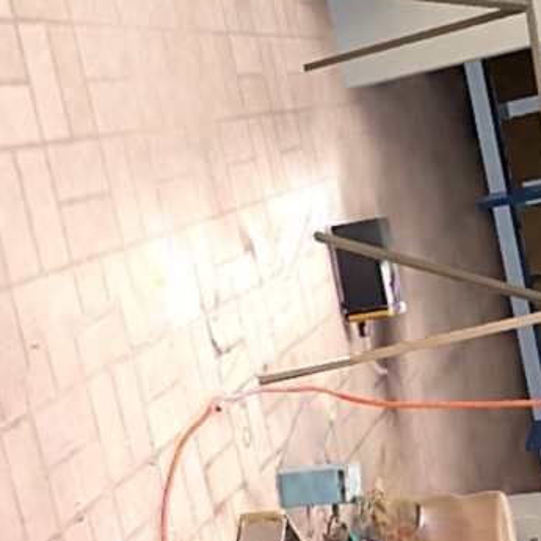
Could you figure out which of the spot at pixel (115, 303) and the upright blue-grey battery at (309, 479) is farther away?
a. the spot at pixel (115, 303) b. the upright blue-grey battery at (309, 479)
b
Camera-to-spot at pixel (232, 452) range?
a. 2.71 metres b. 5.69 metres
a
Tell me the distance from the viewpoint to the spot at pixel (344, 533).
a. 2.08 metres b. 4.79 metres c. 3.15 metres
c
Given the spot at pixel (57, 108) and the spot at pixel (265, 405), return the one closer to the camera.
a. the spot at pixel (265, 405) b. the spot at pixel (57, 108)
b
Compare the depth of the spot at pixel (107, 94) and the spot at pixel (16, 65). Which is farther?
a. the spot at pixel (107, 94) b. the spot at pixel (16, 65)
a
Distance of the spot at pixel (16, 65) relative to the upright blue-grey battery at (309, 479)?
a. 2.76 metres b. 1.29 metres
b
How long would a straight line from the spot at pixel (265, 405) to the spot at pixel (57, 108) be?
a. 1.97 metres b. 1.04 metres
b
